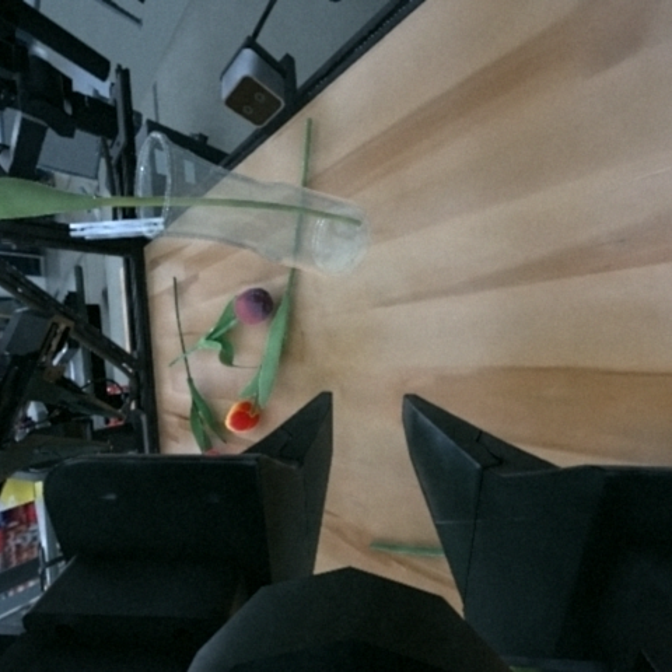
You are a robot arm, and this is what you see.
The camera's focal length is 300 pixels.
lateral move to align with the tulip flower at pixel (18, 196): 14 cm to the left
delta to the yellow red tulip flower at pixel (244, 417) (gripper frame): 11 cm to the left, 11 cm down, 17 cm forward
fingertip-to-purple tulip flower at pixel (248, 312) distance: 20 cm
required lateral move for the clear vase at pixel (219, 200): left
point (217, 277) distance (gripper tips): 33 cm
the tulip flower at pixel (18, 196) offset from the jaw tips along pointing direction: 3 cm
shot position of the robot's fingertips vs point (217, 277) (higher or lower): lower
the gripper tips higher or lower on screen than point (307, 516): higher
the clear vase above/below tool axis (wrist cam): 8 cm up
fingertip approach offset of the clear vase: 5 cm
